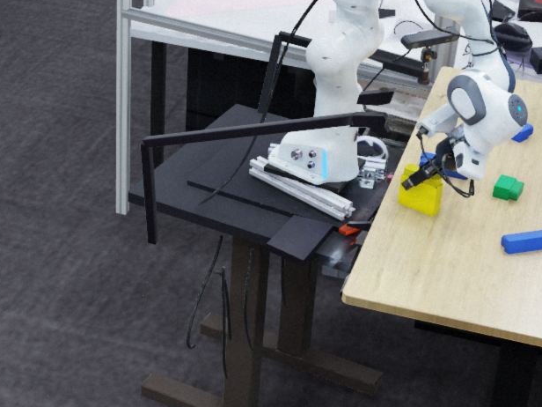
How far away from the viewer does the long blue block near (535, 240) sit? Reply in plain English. Estimated at 296 centimetres.
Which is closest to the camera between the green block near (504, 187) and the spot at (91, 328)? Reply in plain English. The green block near (504, 187) is in front.
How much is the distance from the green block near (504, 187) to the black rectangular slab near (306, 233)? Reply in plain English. I'd say 49 centimetres.
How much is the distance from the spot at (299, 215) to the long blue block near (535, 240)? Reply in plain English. Straight line: 57 centimetres.
